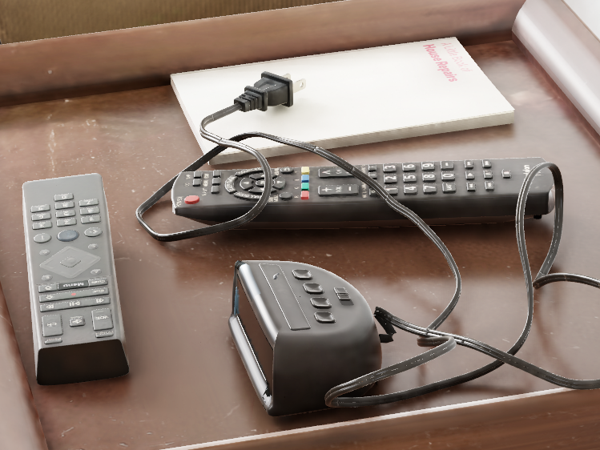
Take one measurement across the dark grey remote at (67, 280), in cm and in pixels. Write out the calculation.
True span ≈ 4.6 cm
Edge pixels: (29, 285), (116, 274)
Span in the image = √((116 - 29)² + (285 - 274)²) = 88 px
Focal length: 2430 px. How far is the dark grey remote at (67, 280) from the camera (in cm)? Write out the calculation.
Distance from the camera = focal length · true span / span in the image = 2430 · 4.6 / 88 = 127.0 cm
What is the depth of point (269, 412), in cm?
117.0
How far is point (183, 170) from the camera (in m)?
1.40
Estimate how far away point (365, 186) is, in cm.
133.4
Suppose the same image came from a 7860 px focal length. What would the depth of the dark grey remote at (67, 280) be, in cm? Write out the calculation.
Distance from the camera = focal length · true span / span in the image = 7860 · 4.6 / 88 = 410.9 cm
